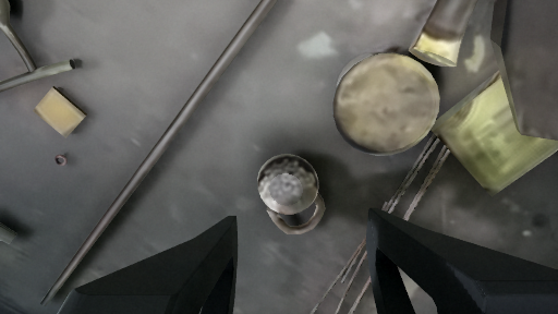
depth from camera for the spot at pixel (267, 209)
0.178 m.
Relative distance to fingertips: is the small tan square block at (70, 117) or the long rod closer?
The long rod.
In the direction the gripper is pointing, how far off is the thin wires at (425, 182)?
0.028 m.
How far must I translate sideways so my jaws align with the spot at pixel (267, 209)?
Left: 0.012 m.
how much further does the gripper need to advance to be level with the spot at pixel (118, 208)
0.024 m.
